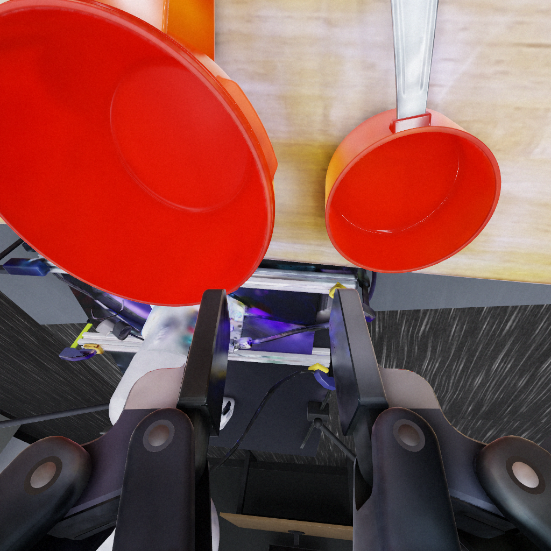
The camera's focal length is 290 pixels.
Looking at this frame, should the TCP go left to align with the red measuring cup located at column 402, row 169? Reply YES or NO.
NO
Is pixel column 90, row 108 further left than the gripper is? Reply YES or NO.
YES
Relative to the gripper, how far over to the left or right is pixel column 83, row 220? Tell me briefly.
12.2 centimetres left.
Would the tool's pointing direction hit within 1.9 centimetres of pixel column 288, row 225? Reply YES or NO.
NO
